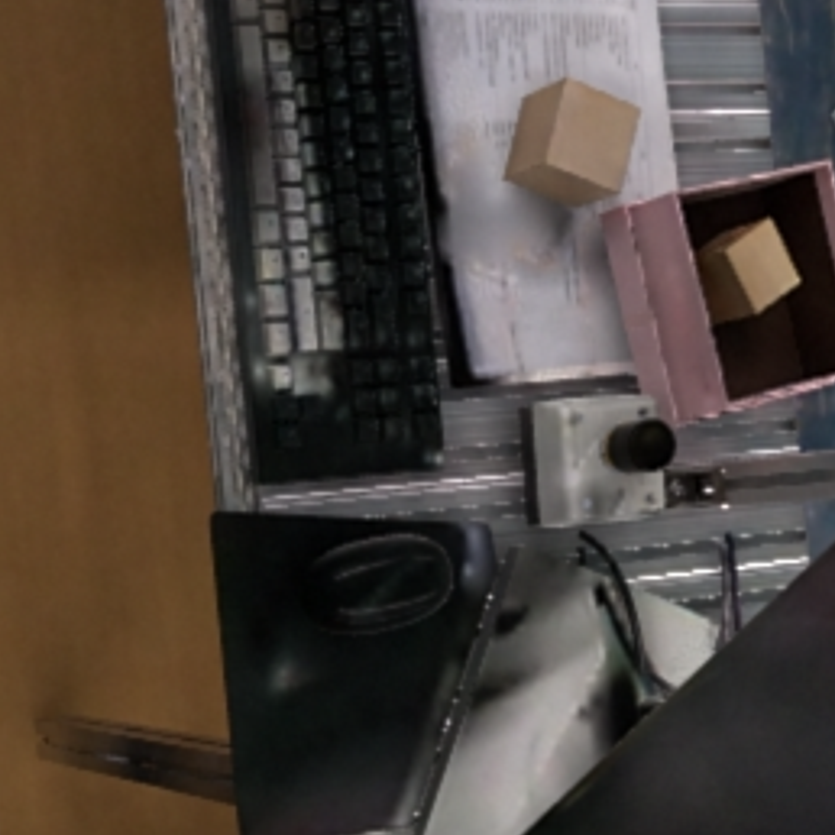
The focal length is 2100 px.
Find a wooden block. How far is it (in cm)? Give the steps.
Position in the image: (584, 169)
Edge pixels: (558, 200), (587, 84)
Size in pixels = sqrt((587 - 558)^2 + (200 - 84)^2) = 120 px
Physical size: about 8.1 cm
Depth = focal length * physical size / size in pixels = 2100 * 8.1 / 120 = 141.8 cm
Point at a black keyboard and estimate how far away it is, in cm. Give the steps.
Position in the image: (351, 250)
Edge pixels: (227, 230), (423, 212)
Size in pixels = sqrt((423 - 227)^2 + (230 - 212)^2) = 197 px
Physical size: about 13.1 cm
Depth = focal length * physical size / size in pixels = 2100 * 13.1 / 197 = 139.6 cm
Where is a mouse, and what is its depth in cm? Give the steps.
Position in the image: (364, 580)
Edge pixels: (301, 603), (449, 566)
Size in pixels = sqrt((449 - 301)^2 + (603 - 566)^2) = 153 px
Physical size: about 10.1 cm
Depth = focal length * physical size / size in pixels = 2100 * 10.1 / 153 = 138.6 cm
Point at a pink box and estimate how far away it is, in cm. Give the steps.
Position in the image: (771, 347)
Edge pixels: (728, 181), (778, 394)
Size in pixels = sqrt((778 - 728)^2 + (394 - 181)^2) = 219 px
Physical size: about 15.6 cm
Depth = focal length * physical size / size in pixels = 2100 * 15.6 / 219 = 149.6 cm
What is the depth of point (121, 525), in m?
2.082
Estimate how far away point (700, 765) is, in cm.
116.9
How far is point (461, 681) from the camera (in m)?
1.406
